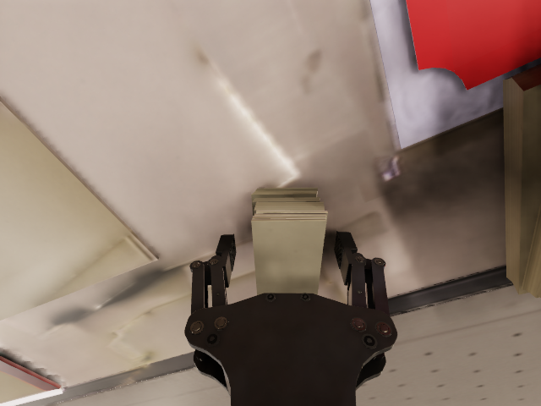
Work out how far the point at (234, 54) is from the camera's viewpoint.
12.6 centimeters
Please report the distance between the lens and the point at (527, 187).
14.5 centimeters
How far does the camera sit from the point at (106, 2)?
11.6 centimeters
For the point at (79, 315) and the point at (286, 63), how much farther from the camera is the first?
11.8 centimeters
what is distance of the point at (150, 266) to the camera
20.8 centimeters
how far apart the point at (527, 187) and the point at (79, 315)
35.6 centimeters
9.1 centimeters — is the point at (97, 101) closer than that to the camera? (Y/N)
N
